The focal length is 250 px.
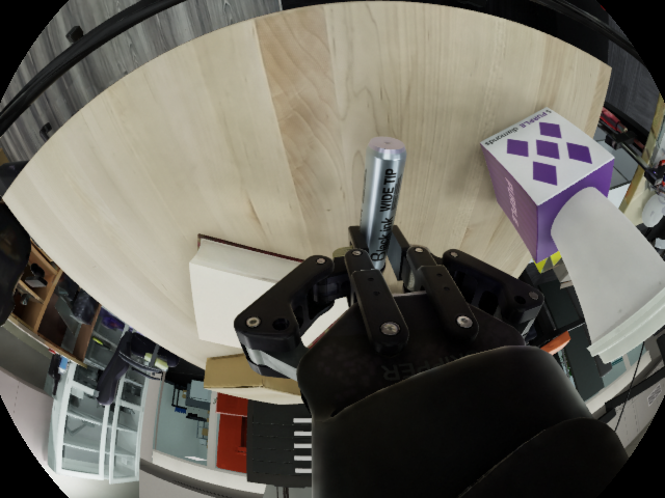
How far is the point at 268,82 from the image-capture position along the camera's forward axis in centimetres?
13.5

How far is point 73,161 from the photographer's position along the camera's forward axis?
0.143 m

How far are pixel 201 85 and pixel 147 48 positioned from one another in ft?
3.573

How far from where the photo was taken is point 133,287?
0.313 meters

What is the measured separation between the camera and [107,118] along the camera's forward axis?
126 mm

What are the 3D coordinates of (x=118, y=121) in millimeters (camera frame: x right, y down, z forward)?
(-174, -103, 132)

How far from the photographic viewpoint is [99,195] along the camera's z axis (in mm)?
180

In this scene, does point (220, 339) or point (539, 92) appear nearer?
point (539, 92)

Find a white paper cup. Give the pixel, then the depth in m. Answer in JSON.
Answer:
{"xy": [597, 273], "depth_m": 0.084}

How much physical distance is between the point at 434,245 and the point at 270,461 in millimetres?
963

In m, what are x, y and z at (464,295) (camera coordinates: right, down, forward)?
(0.073, 0.026, 0.124)

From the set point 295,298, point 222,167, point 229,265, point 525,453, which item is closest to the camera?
point 525,453

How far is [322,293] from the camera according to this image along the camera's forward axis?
0.121 m

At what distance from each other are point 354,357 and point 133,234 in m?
0.290

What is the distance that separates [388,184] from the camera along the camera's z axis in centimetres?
12.0

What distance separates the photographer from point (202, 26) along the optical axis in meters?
0.587

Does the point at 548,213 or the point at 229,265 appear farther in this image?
the point at 229,265

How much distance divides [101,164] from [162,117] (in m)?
0.094
